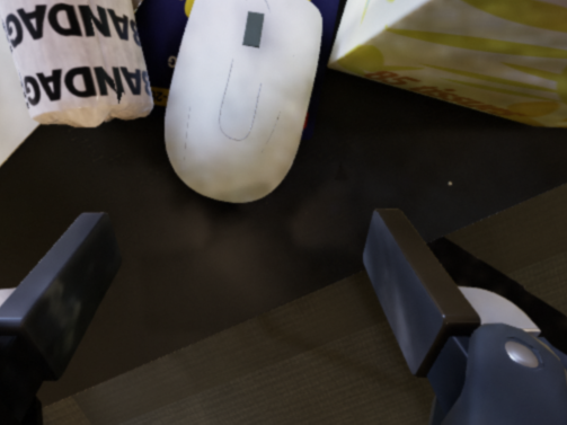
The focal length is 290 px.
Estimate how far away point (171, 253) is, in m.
0.17
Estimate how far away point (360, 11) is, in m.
0.11
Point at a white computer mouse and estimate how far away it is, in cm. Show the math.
Location: (237, 44)
Opposite edges: (173, 75), (307, 106)
Apparent size = sqrt((307 - 173)**2 + (106 - 75)**2) = 138 px
Real size ~ 5.5 cm
Distance from the camera = focal length * real size / apparent size = 290 * 5.5 / 138 = 11.6 cm
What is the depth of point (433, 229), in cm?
16.3
